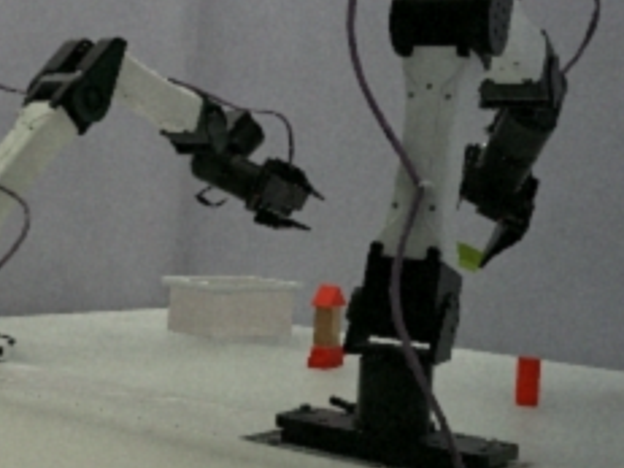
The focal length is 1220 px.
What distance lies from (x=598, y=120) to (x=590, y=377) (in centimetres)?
39.9

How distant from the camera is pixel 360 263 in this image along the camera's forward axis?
80.56 inches

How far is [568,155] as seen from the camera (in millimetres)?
1846

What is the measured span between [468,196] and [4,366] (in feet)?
1.843

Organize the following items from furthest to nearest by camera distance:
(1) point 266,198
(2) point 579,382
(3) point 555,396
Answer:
(1) point 266,198, (2) point 579,382, (3) point 555,396

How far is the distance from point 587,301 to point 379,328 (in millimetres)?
844

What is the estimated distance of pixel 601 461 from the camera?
42.80 inches

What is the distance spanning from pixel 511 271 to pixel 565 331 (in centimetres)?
11.9

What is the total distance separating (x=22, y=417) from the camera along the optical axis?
1.055 meters

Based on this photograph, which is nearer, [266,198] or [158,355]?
[158,355]

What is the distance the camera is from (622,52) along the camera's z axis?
180.1cm

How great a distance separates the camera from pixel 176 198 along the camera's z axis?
7.321 ft

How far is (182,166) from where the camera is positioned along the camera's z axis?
7.341ft

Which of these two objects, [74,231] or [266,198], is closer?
[266,198]

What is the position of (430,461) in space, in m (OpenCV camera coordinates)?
(0.094, 0.181, 0.998)

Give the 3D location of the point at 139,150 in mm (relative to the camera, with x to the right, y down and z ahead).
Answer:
(-305, -148, 2139)

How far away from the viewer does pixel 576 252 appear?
183.9 cm

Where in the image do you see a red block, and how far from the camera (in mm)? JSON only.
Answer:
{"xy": [525, 369], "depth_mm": 1348}
